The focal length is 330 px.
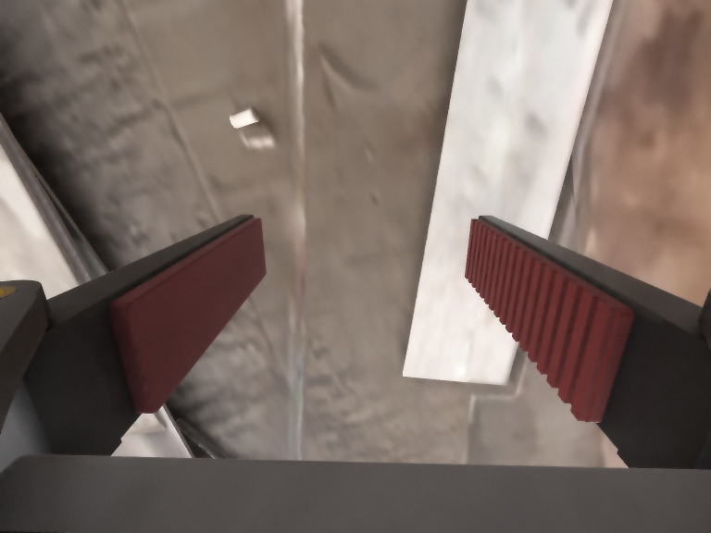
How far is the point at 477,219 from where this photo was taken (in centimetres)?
11.1

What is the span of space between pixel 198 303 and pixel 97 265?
0.12m

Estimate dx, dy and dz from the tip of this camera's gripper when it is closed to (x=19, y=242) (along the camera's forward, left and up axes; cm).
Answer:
(1.5, 14.5, 0.1)

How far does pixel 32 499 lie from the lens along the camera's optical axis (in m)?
0.02

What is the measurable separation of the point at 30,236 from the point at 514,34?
20.9 cm

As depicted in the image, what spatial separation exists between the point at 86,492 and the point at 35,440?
29 mm

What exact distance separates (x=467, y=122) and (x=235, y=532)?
5.70 inches

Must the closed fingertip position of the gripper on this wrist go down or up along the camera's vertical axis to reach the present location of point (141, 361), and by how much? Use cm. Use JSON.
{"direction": "down", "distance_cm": 2.5}

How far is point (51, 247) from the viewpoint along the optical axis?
5.56 inches

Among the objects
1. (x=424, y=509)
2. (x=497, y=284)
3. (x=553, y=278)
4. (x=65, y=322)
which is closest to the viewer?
(x=424, y=509)

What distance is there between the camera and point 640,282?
2.20 inches

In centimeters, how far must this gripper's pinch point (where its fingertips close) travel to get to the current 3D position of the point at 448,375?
9.5

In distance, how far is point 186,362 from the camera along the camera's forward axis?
0.221 ft

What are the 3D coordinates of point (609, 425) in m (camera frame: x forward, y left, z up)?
(0.053, -0.041, -0.025)

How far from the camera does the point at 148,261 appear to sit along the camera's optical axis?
6.7 centimetres

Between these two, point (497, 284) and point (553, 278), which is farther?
point (497, 284)

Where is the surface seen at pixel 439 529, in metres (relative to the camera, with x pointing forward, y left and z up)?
(0.019, -0.005, -0.015)

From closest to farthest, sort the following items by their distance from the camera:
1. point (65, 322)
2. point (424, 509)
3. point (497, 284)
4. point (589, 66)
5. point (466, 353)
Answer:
point (424, 509) → point (65, 322) → point (497, 284) → point (589, 66) → point (466, 353)

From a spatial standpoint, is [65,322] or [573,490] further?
[65,322]

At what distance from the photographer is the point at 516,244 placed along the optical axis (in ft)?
0.27

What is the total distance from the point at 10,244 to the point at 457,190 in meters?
0.19

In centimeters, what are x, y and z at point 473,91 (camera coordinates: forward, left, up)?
(12.9, -4.6, 6.8)

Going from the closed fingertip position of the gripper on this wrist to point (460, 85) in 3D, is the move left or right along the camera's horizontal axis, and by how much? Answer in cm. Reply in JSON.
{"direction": "right", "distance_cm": 3.7}

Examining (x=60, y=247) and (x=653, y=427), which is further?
(x=60, y=247)

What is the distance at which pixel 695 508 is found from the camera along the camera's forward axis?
20mm

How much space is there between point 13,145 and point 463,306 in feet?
0.66

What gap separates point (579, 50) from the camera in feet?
0.40
